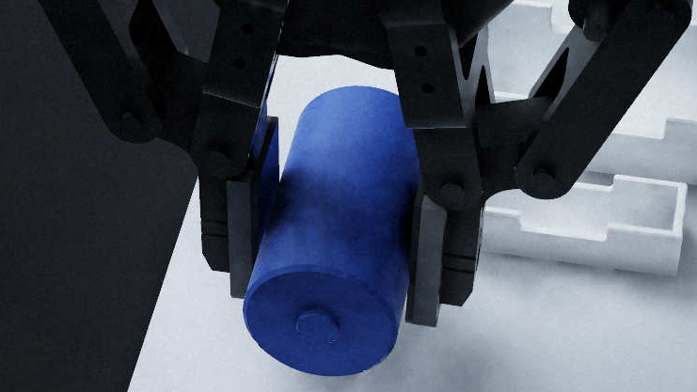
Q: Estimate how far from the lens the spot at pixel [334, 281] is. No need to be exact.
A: 44cm
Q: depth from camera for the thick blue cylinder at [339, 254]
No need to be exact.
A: 45cm
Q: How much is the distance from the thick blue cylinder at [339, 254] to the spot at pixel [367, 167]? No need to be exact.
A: 3cm
